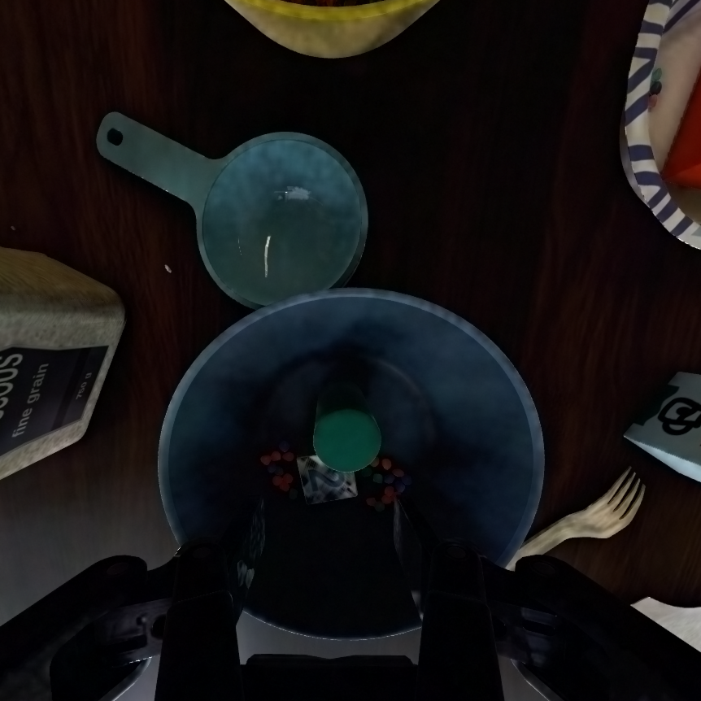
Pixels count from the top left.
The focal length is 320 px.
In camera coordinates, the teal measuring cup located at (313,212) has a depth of eighteen centimetres.
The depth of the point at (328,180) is seventeen centimetres.
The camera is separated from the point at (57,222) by eighteen centimetres.
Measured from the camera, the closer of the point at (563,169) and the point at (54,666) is the point at (54,666).
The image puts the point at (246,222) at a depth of eighteen centimetres.
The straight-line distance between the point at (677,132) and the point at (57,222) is thirty-four centimetres.
